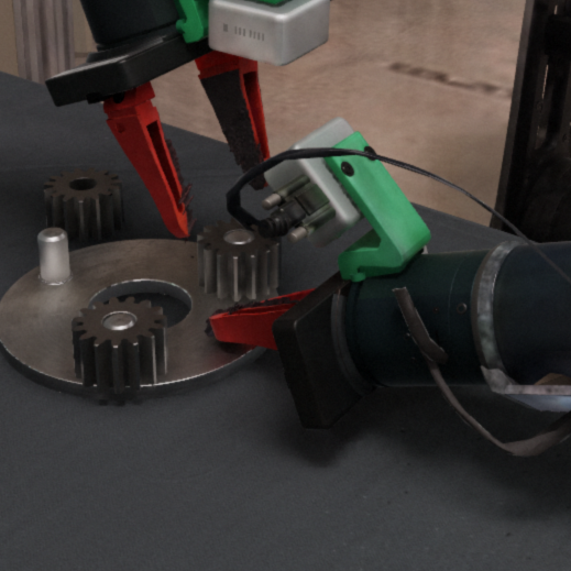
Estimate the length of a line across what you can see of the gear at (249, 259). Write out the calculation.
True size ≈ 4.2 cm
Endpoints: (198, 259), (281, 259)
Size in pixels = 281 − 198 = 83 px
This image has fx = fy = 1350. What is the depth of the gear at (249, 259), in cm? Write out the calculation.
Distance = focal length × true size ÷ size in pixels = 1350 × 4.2 ÷ 83 = 68.3 cm
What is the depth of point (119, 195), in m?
0.743
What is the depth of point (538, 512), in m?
0.552
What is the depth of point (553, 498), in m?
0.560
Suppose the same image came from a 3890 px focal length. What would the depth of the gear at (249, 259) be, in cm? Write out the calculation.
Distance = focal length × true size ÷ size in pixels = 3890 × 4.2 ÷ 83 = 196.8 cm
